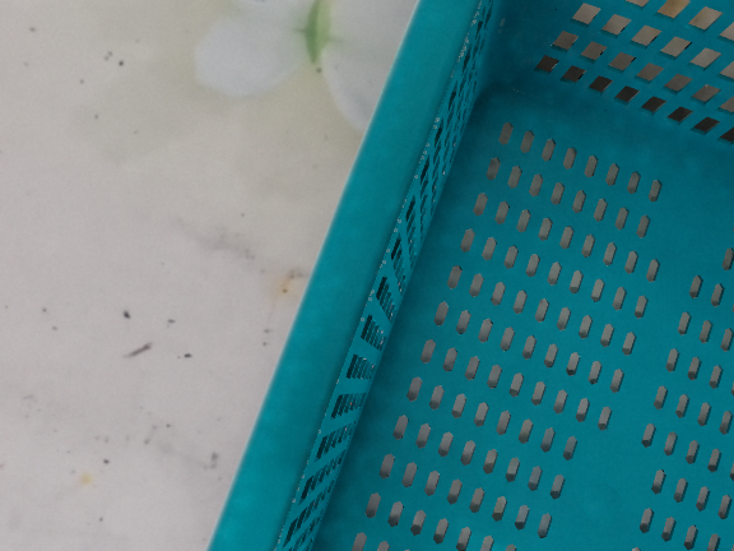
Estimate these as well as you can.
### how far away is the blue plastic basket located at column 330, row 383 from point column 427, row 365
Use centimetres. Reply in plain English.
I get 11.2 cm.

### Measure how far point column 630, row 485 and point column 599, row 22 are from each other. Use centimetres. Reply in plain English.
Somewhere around 16.7 cm.

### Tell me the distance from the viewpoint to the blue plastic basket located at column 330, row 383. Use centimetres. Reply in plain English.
Approximately 13.7 cm.

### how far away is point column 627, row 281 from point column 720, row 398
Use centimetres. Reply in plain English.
It's about 5.7 cm.

